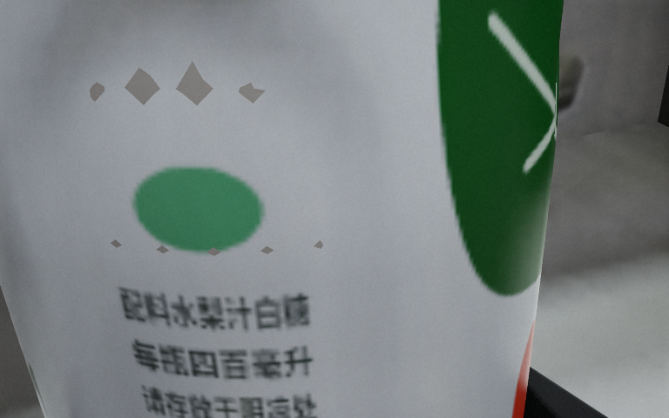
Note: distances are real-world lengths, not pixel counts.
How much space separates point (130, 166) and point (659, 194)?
1.115 feet

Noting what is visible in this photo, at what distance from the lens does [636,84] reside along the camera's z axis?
39.9 cm

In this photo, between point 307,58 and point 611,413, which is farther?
point 611,413

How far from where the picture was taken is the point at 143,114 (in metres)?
0.05

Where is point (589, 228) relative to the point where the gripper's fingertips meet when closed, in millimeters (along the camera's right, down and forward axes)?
(121, -25, 205)

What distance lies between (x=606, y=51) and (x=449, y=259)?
1.209 ft

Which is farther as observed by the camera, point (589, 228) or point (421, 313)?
point (589, 228)

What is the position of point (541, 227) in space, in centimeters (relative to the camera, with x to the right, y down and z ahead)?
(1.8, 0.2, 6.2)

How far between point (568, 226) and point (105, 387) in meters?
0.29

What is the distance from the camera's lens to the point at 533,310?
67 millimetres

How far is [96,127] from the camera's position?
0.05 m

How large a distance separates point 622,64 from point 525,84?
0.37 m

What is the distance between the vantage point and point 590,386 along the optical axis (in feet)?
0.76

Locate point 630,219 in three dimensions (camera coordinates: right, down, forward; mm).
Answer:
(137, 5, 322)

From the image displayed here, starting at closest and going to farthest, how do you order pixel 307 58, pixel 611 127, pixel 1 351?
pixel 307 58 → pixel 1 351 → pixel 611 127

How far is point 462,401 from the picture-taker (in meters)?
0.06

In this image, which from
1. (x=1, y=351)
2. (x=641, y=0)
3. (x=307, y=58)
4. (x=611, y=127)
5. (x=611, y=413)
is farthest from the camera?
(x=611, y=127)

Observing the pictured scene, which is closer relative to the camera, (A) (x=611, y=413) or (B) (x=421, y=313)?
(B) (x=421, y=313)

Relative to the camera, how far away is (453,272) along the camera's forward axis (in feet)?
0.18

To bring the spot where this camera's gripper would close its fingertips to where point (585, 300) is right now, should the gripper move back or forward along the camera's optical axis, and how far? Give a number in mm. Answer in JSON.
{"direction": "forward", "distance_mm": 160}

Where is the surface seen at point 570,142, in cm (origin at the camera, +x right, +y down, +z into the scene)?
(13.5, -3.8, 39.8)

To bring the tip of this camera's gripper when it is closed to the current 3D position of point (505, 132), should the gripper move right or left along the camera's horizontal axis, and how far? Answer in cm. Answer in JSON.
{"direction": "right", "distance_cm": 1.8}

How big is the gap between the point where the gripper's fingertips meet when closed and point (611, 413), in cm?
14.8

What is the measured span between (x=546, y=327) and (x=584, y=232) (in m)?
0.07

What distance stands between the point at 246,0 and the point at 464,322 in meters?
0.03

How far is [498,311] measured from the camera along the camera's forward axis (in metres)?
0.06

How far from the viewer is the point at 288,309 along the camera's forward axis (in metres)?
0.05
